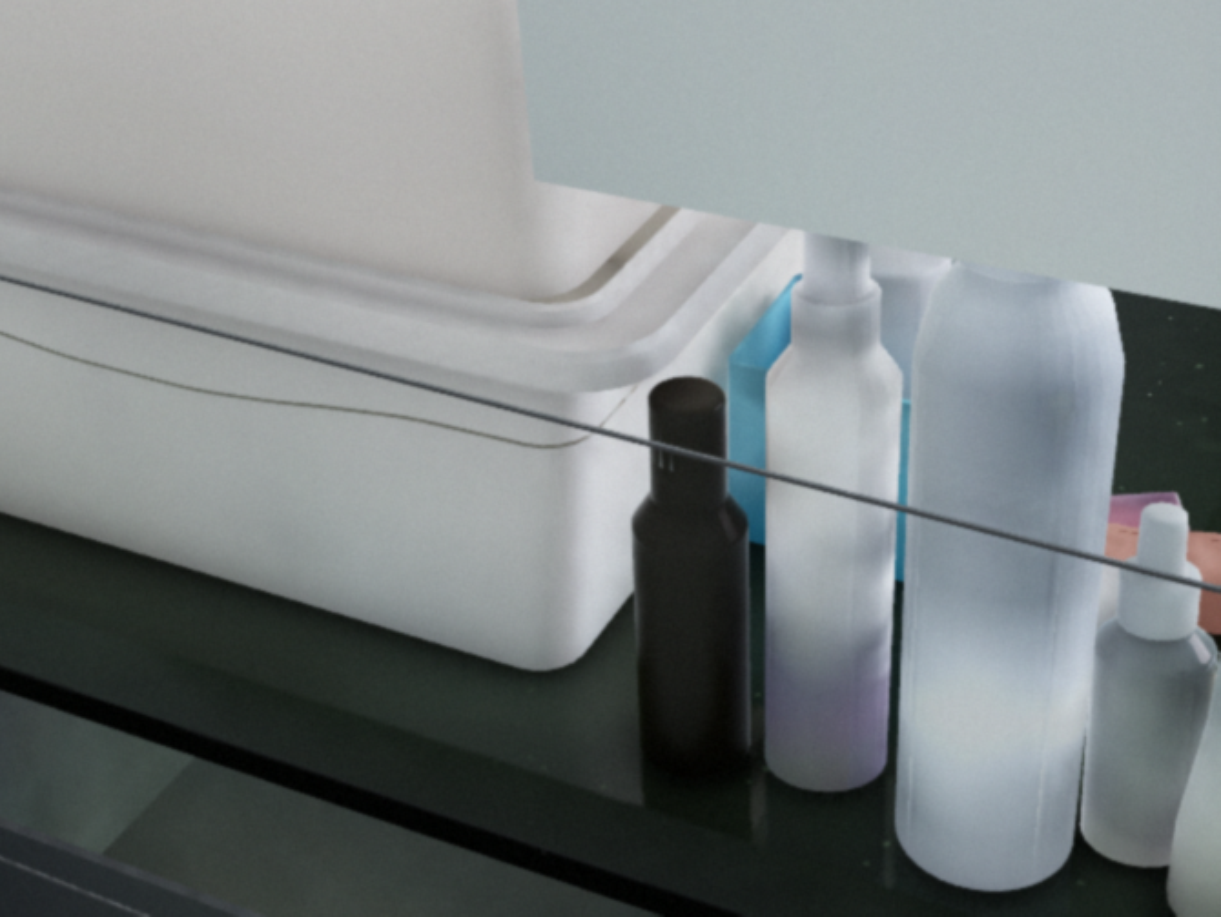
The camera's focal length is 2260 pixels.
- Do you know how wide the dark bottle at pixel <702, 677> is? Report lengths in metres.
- 0.034 m.
